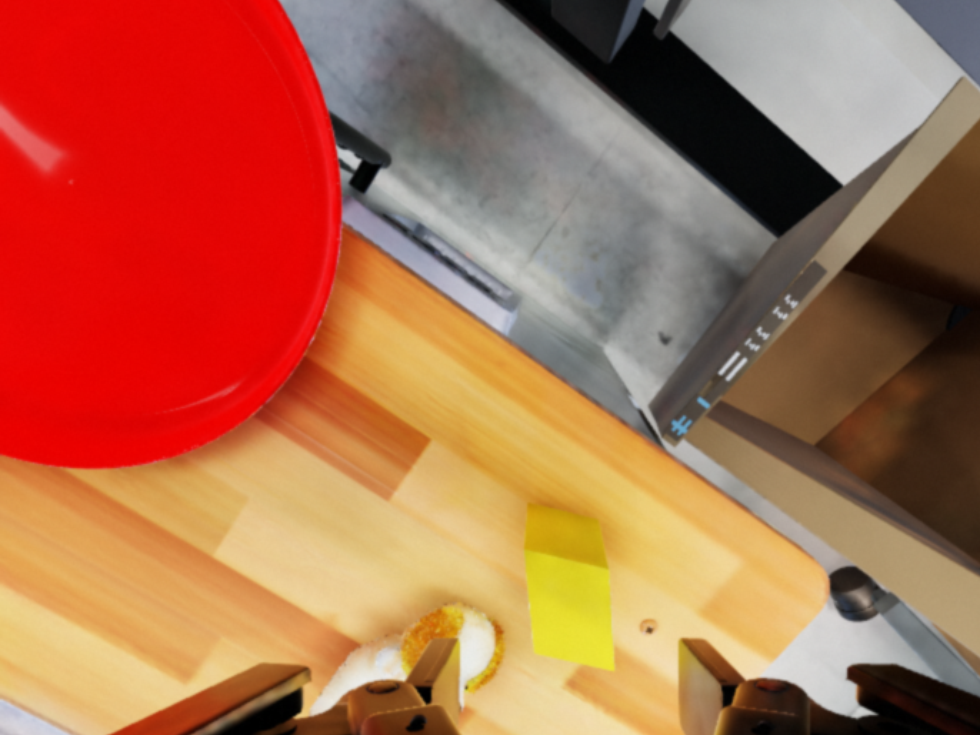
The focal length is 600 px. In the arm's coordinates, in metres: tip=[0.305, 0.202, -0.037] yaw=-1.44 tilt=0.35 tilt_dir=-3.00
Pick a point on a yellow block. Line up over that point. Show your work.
Yellow block: at (579, 631)
Spot straight below the gripper: (562, 586)
Offset right in the picture ≈ 0.006 m
Offset up in the picture ≈ -0.017 m
Picture right, in the arm's axes = (cos(yaw), sin(yaw)) = (cos(-1.44), sin(-1.44)) = (0.130, -0.991)
Picture up, in the arm's axes = (-sin(yaw), cos(yaw)) = (0.991, 0.130)
Move = offset right × picture right + offset up × picture up = 0.006 × (0.130, -0.991) + (-0.017) × (0.991, 0.130) = (-0.016, -0.008) m
Target = tip + move = (0.305, 0.202) + (-0.016, -0.008) = (0.289, 0.194) m
Distance to move = √((-0.016)² + (-0.008)²) = 0.018 m
Lined up already (within 0.02 m)? 0.018 < 0.02, so yes
